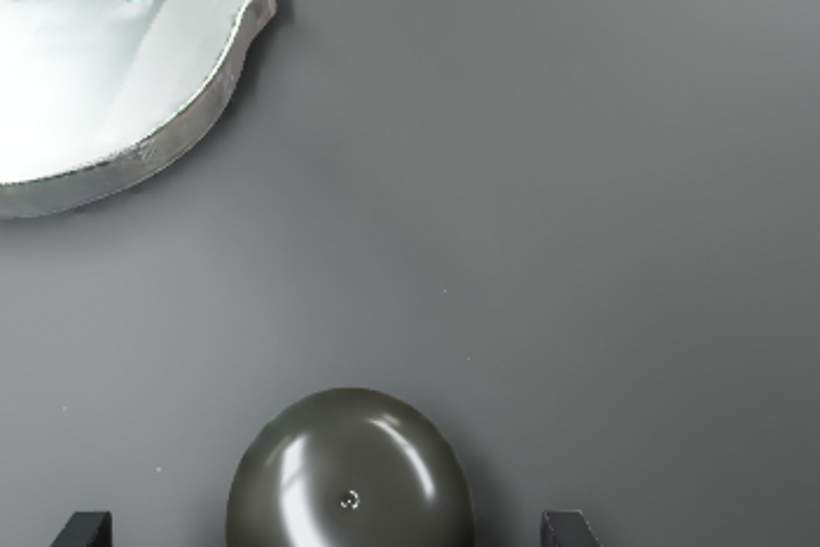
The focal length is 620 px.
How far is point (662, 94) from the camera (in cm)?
24.2
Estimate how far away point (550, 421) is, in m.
0.17
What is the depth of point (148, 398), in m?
0.18
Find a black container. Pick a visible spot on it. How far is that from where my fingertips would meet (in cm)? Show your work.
Where the fingertips would meet: pixel (330, 517), depth ~ 13.9 cm
Black container: pixel (391, 503), depth ~ 11.5 cm
Forward = object depth - fingertip depth = 11.5 - 13.9 = -2.4 cm
Right of the fingertips ~ 1.1 cm
Down from the fingertips ~ -1.6 cm
Straight-line distance = sqrt(forward**2 + right**2 + down**2) = sqrt((-2.4)**2 + 1.1**2 + (-1.6)**2) = 3.1 cm
